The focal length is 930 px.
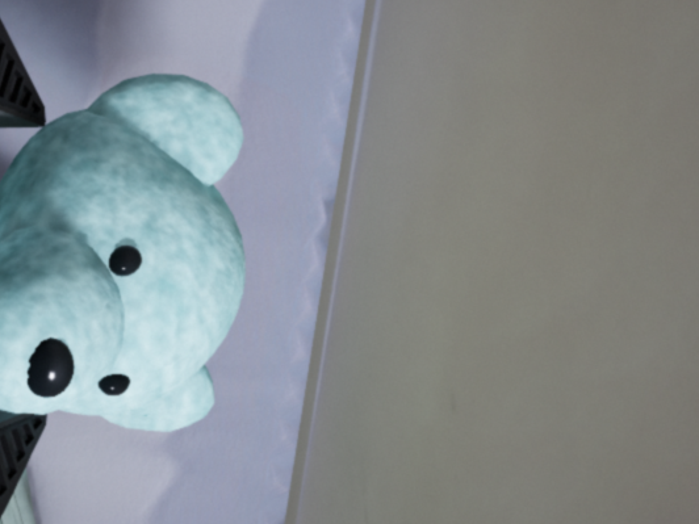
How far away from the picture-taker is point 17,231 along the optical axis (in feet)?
0.557

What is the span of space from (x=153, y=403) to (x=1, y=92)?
7.5cm

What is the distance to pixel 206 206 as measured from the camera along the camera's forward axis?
0.192 metres

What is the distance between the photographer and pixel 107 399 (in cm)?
18.5

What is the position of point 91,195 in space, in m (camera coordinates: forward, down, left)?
(0.174, -0.013, 0.048)

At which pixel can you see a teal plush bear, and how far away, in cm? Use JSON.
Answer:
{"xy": [66, 247], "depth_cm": 16.6}

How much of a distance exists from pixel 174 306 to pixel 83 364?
0.082 ft

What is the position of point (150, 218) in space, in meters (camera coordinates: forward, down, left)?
(0.178, -0.008, 0.038)

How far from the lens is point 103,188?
175mm

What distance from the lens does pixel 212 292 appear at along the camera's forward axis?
0.189 m

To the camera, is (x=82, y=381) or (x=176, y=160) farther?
(x=176, y=160)

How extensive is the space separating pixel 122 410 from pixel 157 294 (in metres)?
0.032

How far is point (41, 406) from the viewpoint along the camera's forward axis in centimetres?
16.1

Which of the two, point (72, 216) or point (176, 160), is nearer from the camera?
point (72, 216)

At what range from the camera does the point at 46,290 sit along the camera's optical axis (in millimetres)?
157

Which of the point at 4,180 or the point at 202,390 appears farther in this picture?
the point at 202,390

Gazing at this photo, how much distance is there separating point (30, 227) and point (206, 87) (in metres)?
0.050

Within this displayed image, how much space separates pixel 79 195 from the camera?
0.570 ft
